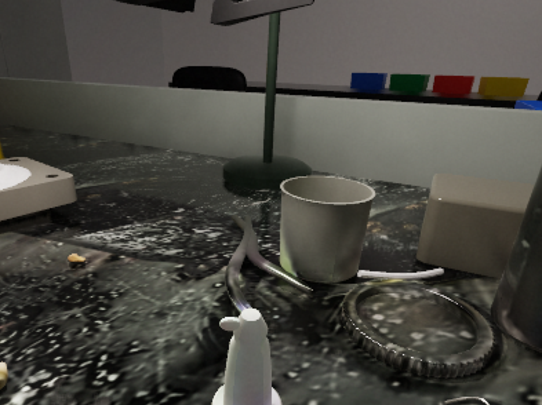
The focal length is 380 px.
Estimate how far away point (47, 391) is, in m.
0.16
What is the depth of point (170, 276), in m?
0.25
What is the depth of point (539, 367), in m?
0.18
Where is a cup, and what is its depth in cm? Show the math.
Position in the image: (331, 243)
Edges: (280, 229), (366, 229)
Span in pixels = 366 - 280 = 86 px
Physical span: about 5.4 cm
Distance from the camera = focal length * physical span / span in pixels = 380 * 5.4 / 86 = 23.9 cm
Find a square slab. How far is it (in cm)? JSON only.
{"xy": [33, 189], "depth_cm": 31.2}
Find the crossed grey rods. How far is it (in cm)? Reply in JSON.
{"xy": [232, 283], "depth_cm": 22.4}
